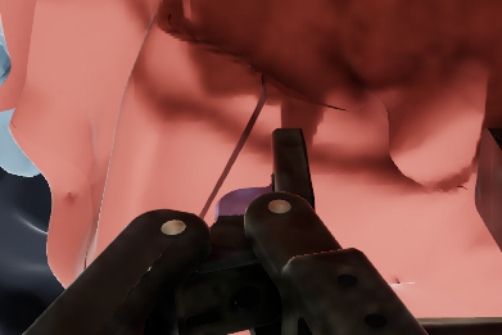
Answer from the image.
gripper-frame in-plane TCP move to the surface at 356,71 - 0.005 meters to the left, then 0.015 meters up
the surface at 356,71 approach depth from the gripper tips - 0.026 meters
